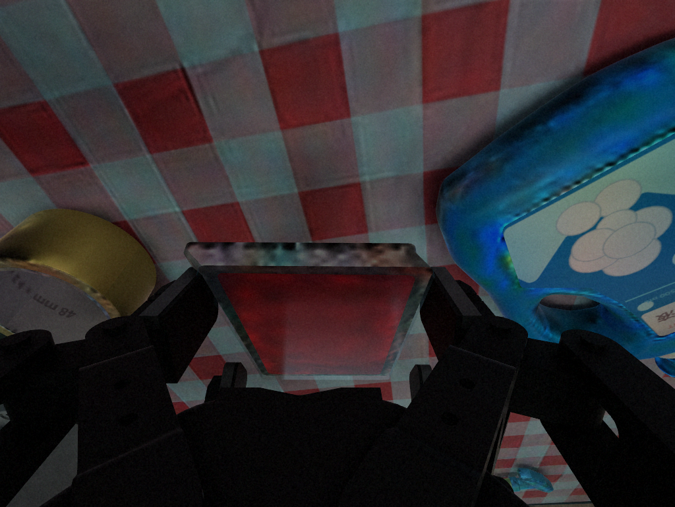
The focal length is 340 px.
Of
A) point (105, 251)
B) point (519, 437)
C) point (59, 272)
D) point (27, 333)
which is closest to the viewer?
point (27, 333)

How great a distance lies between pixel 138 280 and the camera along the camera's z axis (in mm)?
237

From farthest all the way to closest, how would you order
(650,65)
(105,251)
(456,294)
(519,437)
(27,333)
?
(519,437) → (105,251) → (650,65) → (456,294) → (27,333)

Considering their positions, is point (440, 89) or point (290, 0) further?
point (440, 89)

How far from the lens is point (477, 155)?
0.188 metres

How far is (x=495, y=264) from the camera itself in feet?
0.641

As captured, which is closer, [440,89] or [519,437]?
[440,89]

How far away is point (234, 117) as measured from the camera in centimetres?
18.8

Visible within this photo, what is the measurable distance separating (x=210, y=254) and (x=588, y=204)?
179mm

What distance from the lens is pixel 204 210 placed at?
0.227 metres

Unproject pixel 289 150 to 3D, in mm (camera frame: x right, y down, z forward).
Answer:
(-29, -61, 200)

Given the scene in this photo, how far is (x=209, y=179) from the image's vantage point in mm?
213

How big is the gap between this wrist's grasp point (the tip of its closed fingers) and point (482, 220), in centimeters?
9.9

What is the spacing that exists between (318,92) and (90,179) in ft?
0.506

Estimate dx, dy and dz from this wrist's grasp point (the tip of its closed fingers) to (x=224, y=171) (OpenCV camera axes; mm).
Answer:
(-63, -64, 79)

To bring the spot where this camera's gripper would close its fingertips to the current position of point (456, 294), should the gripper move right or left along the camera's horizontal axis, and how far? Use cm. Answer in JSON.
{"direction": "right", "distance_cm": 4.3}

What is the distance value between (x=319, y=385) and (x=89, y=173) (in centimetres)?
28.5

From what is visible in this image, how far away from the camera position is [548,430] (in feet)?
0.267

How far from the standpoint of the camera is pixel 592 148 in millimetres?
152

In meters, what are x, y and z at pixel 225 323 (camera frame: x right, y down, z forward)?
(-0.101, 0.063, 0.303)

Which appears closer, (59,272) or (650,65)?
(650,65)

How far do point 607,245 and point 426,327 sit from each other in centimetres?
13.8

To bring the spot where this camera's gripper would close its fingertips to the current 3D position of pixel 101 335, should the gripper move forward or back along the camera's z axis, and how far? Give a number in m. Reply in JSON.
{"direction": "back", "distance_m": 0.051}

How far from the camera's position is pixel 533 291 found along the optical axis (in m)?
0.209

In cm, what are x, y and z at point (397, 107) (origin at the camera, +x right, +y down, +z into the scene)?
(3.3, -8.0, 18.4)

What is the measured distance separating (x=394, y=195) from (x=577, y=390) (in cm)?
16.1

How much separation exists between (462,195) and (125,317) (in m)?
0.159
